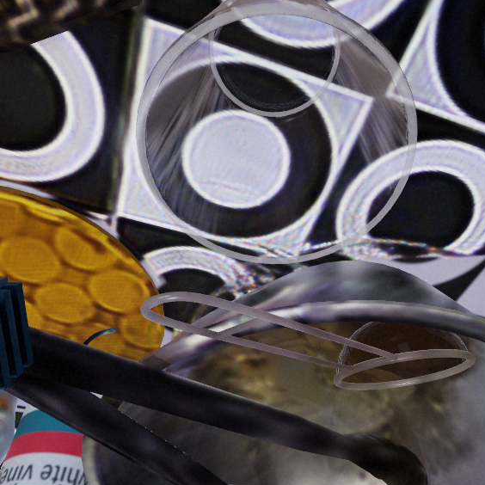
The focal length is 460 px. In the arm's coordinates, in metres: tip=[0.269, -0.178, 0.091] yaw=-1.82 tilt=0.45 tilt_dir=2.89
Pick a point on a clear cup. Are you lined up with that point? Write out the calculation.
Clear cup: pixel (318, 151)
Going straight down, the gripper lands at: (270, 83)
Gap right in the picture ≈ 0.018 m
Gap up in the picture ≈ -0.012 m
Picture right, in the arm's axes = (cos(yaw), sin(yaw)) = (cos(-1.82), sin(-1.82)) = (-0.247, -0.969)
Picture up, in the arm's axes = (-sin(yaw), cos(yaw)) = (0.969, -0.247)
Move = gap right × picture right + gap up × picture up = 0.018 × (-0.247, -0.969) + (-0.012) × (0.969, -0.247) = (-0.016, -0.014) m
Goal = tip + move = (0.269, -0.178) + (-0.016, -0.014) = (0.253, -0.192) m
Distance to move = √((-0.016)² + (-0.014)²) = 0.021 m
Lined up (within 0.02 m)? 0.021 ≥ 0.02, so no
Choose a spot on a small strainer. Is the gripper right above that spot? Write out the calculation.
Small strainer: pixel (394, 344)
Going straight down, the gripper lands at: (270, 83)
Gap right in the picture ≈ 0.063 m
Gap up in the picture ≈ -0.113 m
Picture right, in the arm's axes = (cos(yaw), sin(yaw)) = (cos(-1.82), sin(-1.82)) = (-0.247, -0.969)
Picture up, in the arm's axes = (-sin(yaw), cos(yaw)) = (0.969, -0.247)
Move = gap right × picture right + gap up × picture up = 0.063 × (-0.247, -0.969) + (-0.113) × (0.969, -0.247) = (-0.125, -0.033) m
Goal = tip + move = (0.269, -0.178) + (-0.125, -0.033) = (0.144, -0.211) m
Distance to move = √((-0.125)² + (-0.033)²) = 0.129 m
Lined up (within 0.02 m)? 0.129 ≥ 0.02, so no
